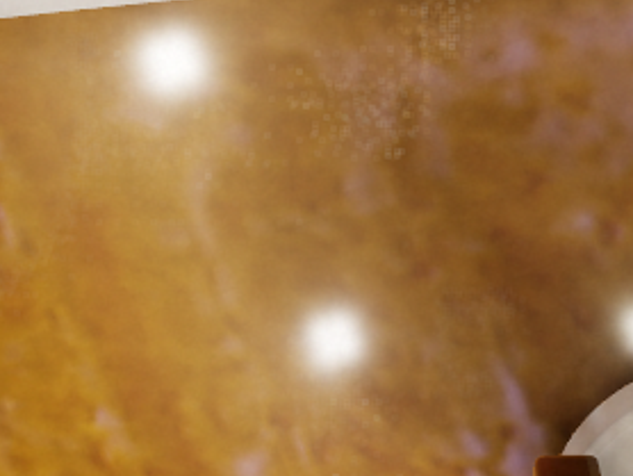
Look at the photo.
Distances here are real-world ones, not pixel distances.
[INFO] d(pixel (602,354), pixel (140,436)): 6 cm
[INFO] measured depth of pixel (602,354): 18 cm
[INFO] pixel (602,351) camera distance: 18 cm
